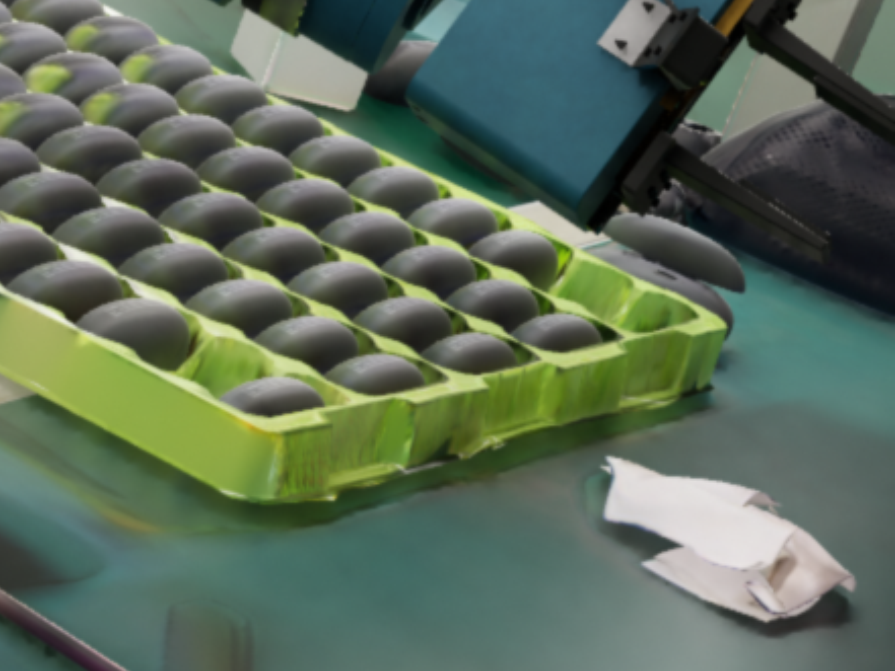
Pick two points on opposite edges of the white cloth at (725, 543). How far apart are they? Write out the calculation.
Actual size ~ 9.9 cm
Edge pixels: (607, 502), (854, 588)
Size in pixels = sqrt((854 - 607)**2 + (588 - 502)**2) = 262 px
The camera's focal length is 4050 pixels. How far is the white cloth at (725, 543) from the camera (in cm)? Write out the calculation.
Distance = focal length * actual size / size in pixels = 4050 * 9.9 / 262 = 153.0 cm
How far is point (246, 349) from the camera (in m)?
1.47
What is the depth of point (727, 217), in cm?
192.1
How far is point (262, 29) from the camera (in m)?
1.92
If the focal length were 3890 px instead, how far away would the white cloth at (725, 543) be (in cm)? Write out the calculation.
Distance = focal length * actual size / size in pixels = 3890 * 9.9 / 262 = 147.0 cm
